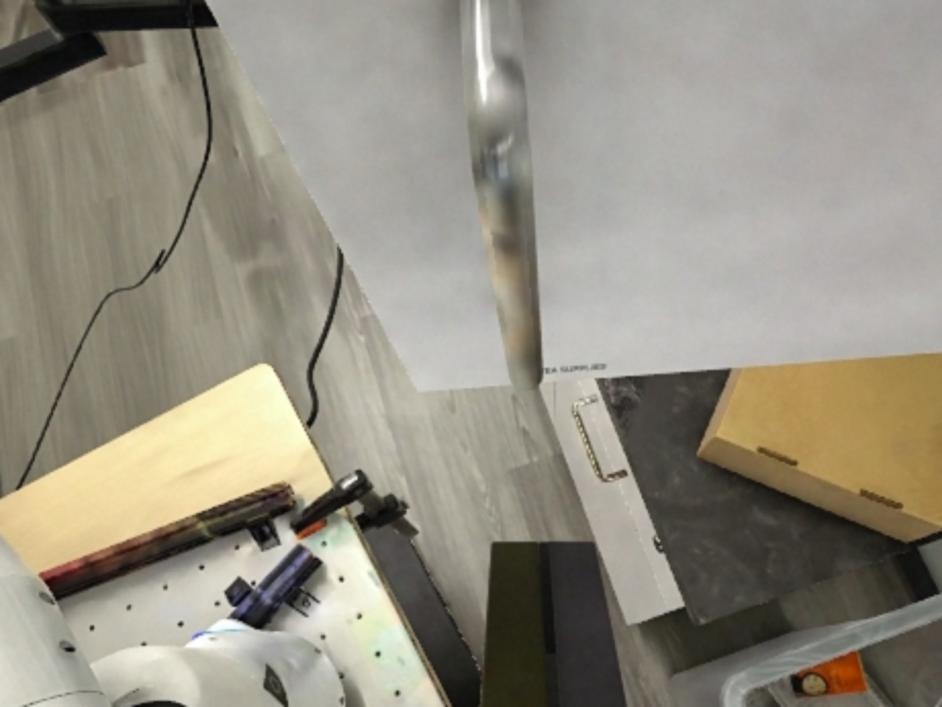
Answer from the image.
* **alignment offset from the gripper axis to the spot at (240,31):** Left by 4.9 cm / up by 7.3 cm
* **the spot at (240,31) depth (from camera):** 11.8 cm
